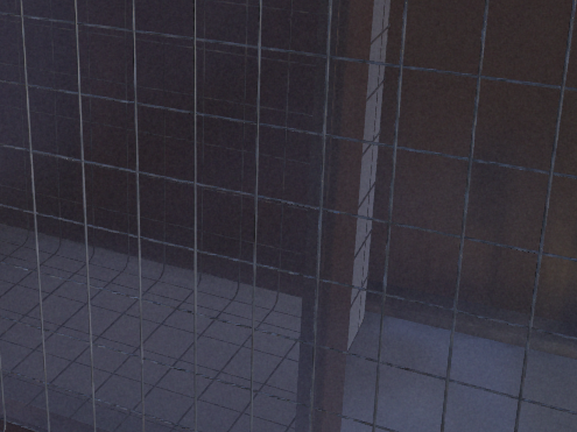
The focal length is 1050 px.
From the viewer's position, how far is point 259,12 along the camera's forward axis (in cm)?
44.8

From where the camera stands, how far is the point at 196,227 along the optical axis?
0.502 metres

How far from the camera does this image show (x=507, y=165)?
0.425 meters

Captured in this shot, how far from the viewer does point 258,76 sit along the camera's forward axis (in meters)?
0.459

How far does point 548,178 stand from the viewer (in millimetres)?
420

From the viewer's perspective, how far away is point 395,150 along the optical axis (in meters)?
0.443

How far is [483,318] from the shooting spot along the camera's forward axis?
17.82 inches

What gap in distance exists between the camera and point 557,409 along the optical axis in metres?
0.452
